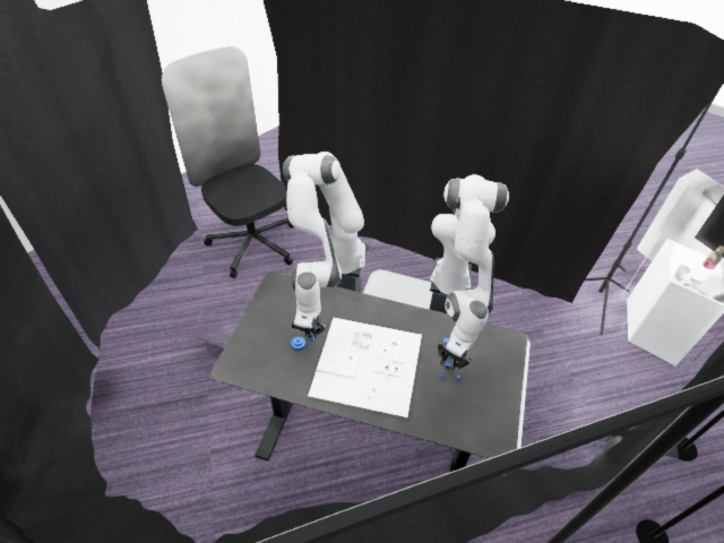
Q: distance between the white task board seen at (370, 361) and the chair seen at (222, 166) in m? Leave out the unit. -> 1.84
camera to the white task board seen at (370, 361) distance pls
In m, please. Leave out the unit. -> 2.06
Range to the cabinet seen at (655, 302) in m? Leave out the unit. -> 2.81
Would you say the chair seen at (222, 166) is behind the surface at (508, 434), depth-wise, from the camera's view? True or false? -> true
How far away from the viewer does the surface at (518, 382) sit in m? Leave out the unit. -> 2.02
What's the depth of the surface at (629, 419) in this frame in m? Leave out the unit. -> 0.59
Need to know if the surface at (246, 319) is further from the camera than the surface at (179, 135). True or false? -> false
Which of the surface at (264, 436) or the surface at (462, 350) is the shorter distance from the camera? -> surface at (462, 350)
